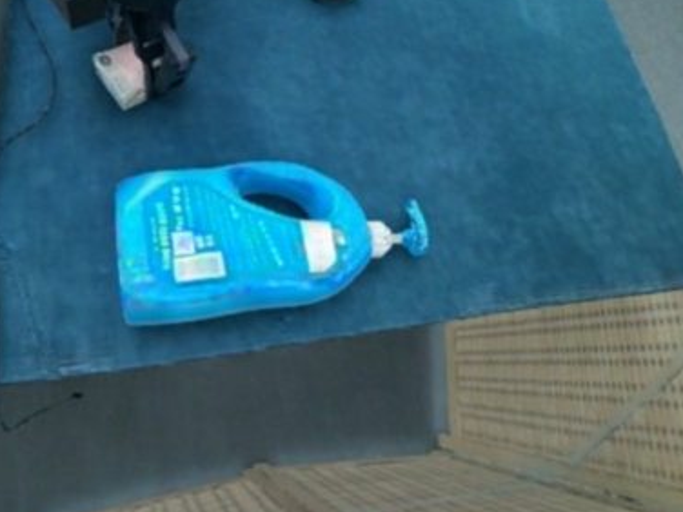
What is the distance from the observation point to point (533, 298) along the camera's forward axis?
1.811ft

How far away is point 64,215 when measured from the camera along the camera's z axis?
0.368 m

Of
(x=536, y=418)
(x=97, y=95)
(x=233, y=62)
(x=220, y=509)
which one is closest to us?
(x=97, y=95)

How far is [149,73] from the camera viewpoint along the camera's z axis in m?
0.376

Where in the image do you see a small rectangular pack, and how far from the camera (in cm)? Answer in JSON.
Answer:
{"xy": [120, 66], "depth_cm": 39.8}

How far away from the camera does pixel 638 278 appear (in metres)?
0.623

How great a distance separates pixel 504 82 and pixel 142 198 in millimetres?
495

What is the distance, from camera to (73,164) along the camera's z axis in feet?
1.252

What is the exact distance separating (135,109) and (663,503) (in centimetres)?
92.7

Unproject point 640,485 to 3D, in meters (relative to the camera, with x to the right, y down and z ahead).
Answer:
(0.444, 0.354, 0.846)

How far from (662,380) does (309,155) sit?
0.696m

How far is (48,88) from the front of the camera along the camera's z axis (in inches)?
15.32

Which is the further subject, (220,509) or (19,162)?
(220,509)

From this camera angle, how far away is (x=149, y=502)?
0.905 metres

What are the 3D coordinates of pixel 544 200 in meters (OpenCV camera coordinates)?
(0.226, -0.068, 0.600)

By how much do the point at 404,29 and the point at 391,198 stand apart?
23.8 centimetres

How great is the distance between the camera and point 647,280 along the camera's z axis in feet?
2.058

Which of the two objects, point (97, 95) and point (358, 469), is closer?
point (97, 95)

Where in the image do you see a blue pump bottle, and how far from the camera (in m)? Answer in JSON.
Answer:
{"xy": [186, 265], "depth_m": 0.341}
